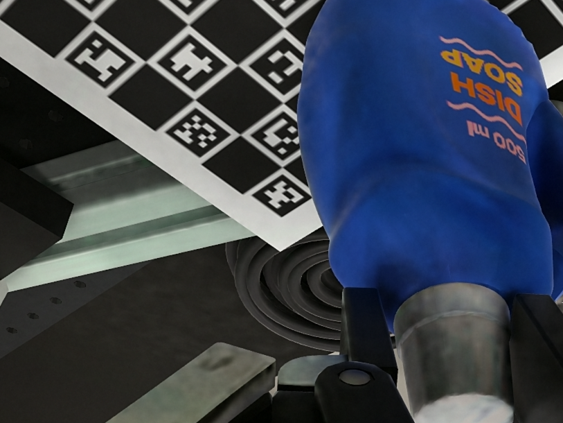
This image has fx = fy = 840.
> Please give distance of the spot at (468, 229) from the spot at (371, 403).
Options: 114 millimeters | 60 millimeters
60 millimeters
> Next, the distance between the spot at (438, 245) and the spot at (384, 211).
13 millimeters
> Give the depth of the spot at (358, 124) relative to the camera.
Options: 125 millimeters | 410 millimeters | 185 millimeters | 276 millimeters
185 millimeters
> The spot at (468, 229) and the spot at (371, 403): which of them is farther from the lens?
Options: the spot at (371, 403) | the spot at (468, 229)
the spot at (468, 229)
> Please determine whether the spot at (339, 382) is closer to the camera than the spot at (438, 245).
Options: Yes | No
Yes
